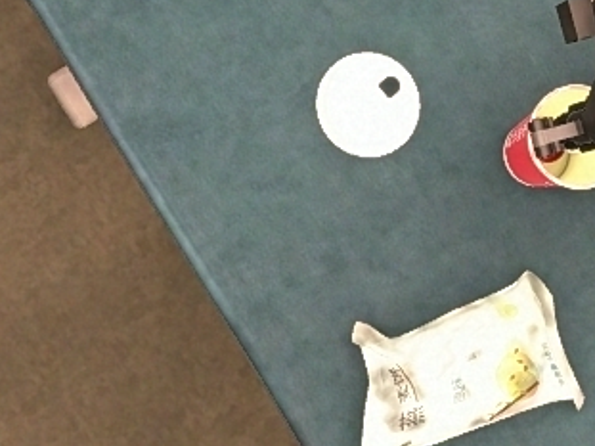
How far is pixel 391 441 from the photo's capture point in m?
1.302

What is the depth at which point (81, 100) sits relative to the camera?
6.615ft

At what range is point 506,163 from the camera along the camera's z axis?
4.445 feet

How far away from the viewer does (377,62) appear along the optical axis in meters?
1.331

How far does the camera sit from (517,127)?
4.347ft

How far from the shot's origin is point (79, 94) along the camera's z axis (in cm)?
201.6

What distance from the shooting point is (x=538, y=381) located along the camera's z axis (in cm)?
132.1

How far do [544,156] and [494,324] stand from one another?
0.210 metres

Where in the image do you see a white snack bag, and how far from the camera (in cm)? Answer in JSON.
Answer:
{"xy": [517, 364], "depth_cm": 131.6}

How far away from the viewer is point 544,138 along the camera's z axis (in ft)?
3.751

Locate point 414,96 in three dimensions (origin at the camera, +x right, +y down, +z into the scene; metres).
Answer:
(0.089, -0.096, 1.333)

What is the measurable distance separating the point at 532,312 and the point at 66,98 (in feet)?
2.760

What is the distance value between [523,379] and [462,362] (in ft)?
0.165

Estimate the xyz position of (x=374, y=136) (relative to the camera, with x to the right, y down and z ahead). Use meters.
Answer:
(0.058, -0.065, 1.328)
